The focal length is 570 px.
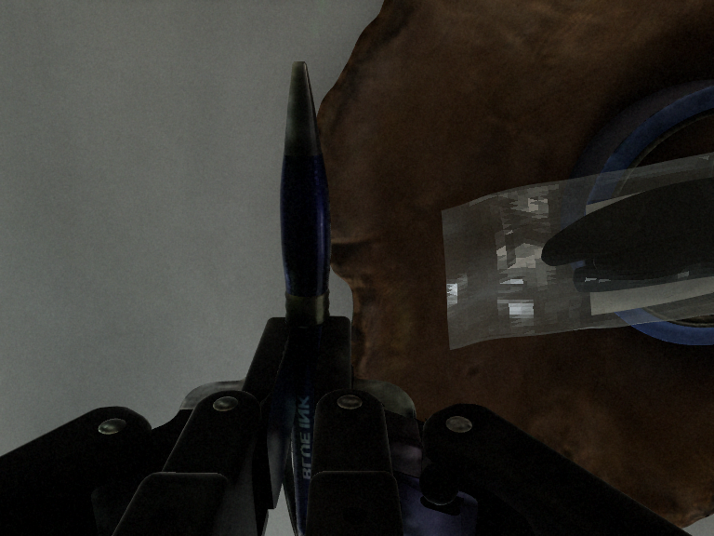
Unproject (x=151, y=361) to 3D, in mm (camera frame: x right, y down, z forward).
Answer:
(-94, 42, 257)

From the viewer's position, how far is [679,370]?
0.777 feet

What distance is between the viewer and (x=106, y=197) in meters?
0.231

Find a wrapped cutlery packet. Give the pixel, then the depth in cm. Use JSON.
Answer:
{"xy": [633, 226], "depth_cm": 18.0}

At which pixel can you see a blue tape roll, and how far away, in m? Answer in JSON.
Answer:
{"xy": [665, 112], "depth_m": 0.186}

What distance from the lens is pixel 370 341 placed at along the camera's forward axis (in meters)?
0.196

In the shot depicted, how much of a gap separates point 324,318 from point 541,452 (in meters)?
0.062

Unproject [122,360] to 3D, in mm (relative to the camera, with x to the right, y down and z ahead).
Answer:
(-106, 42, 256)

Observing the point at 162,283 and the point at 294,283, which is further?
the point at 162,283

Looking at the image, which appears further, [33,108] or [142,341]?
[142,341]

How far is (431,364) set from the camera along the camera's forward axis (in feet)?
0.703

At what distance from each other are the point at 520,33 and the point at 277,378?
14.0cm

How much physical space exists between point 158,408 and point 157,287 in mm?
62

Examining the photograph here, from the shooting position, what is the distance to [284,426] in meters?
0.121

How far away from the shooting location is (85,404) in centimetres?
26.4

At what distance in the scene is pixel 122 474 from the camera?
0.092 meters

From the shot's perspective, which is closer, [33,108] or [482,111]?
[482,111]

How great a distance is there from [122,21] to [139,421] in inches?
6.73

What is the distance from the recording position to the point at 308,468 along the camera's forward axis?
148 mm
